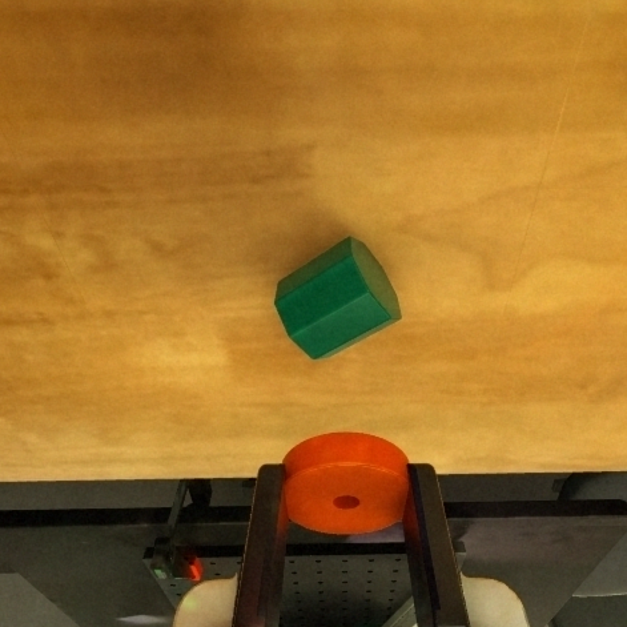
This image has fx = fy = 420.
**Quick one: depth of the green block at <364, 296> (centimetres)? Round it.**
15 centimeters

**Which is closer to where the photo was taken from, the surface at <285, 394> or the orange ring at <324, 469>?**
The orange ring at <324, 469>

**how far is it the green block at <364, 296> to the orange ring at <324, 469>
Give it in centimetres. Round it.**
7 centimeters

